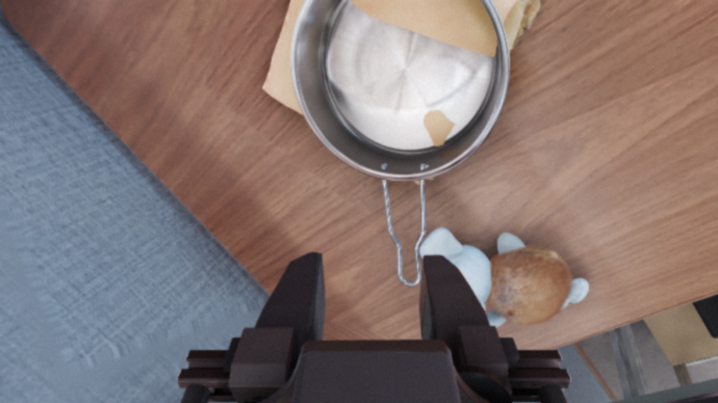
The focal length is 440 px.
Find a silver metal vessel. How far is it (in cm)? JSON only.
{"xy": [359, 61], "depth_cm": 22.0}
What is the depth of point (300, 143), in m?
0.260
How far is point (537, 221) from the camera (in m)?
0.245
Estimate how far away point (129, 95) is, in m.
0.274
